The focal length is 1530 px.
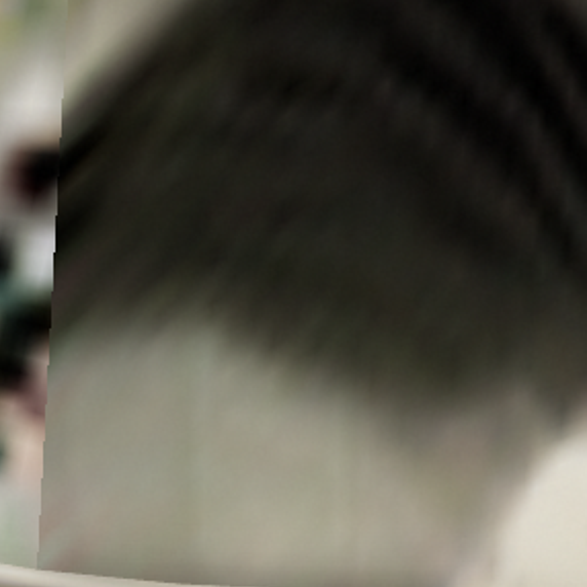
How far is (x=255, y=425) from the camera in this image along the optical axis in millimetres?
66

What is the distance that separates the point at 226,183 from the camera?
0.218 ft

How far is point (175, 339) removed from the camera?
6.7 centimetres

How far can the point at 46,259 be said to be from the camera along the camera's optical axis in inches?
2.76

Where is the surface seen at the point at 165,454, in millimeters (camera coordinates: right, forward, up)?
(-6, 66, -7)

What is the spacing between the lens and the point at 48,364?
0.227 feet

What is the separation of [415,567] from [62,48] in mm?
28

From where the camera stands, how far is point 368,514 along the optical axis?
65 mm

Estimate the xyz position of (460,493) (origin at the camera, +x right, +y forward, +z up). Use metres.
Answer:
(0.007, 0.066, -0.008)

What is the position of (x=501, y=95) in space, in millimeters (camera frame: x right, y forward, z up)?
(9, 67, 9)

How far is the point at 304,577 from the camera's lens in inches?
2.55

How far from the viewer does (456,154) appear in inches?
2.62

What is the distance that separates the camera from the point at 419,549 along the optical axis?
0.214ft
